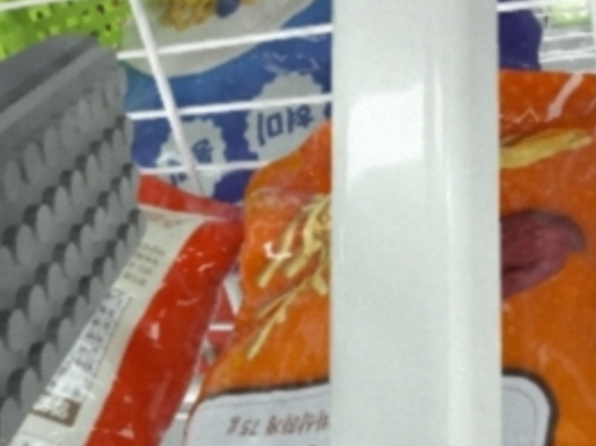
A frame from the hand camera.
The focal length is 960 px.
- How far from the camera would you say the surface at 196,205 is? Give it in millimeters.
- 371 mm.
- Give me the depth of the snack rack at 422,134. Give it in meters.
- 0.100 m.
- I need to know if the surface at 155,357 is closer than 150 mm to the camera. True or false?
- False.
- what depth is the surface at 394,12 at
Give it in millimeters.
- 103 mm.
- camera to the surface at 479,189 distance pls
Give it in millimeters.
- 102 mm.
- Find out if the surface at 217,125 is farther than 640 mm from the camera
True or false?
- False.
